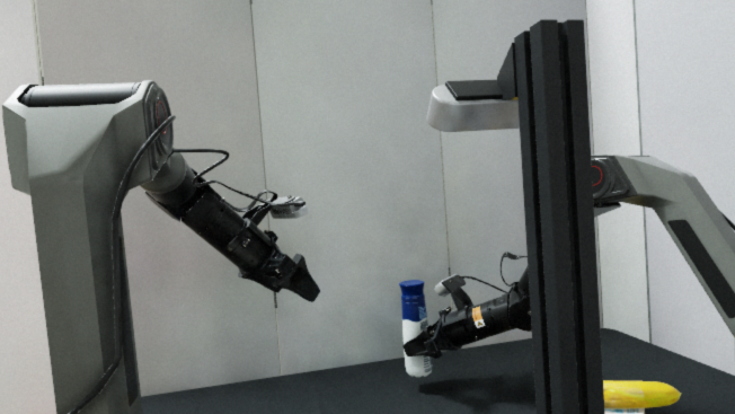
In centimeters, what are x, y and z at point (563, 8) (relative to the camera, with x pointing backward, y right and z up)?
(-108.4, 47.8, 48.6)

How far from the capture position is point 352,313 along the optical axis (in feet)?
3.226

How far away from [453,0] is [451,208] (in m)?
0.481

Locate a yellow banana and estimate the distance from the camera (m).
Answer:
(614, 399), 0.636 m

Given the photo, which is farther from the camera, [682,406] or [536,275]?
[682,406]

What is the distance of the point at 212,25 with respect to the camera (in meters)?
0.908

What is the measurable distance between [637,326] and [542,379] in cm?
90.6

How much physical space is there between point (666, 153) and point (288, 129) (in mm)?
794

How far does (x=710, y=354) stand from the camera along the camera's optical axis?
2.819ft

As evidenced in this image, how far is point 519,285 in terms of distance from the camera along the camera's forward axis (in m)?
0.708

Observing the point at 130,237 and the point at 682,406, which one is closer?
the point at 682,406

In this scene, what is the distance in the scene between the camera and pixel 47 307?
265 millimetres

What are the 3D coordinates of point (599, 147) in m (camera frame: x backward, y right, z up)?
(-1.093, 0.572, 0.147)

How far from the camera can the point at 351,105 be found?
974 mm

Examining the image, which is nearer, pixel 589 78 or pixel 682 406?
pixel 682 406

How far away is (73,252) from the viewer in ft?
0.872

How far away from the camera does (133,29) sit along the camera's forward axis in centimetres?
87.5

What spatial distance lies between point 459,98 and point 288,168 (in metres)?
0.677
